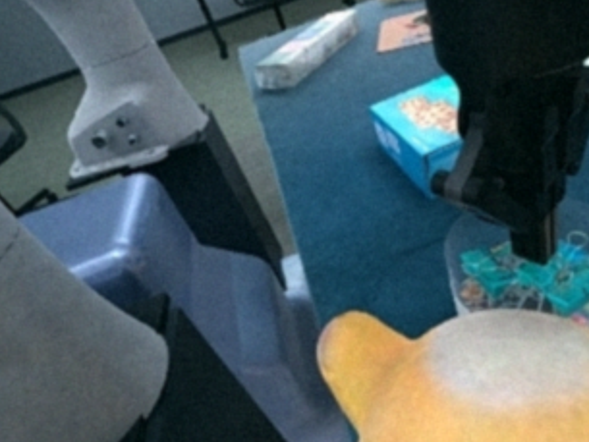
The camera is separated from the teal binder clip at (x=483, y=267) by 25.0cm.
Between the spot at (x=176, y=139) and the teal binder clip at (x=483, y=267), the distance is 57.0cm.
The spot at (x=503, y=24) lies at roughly 14.0cm from the camera.
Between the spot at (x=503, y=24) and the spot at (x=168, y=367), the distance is 33.3cm.
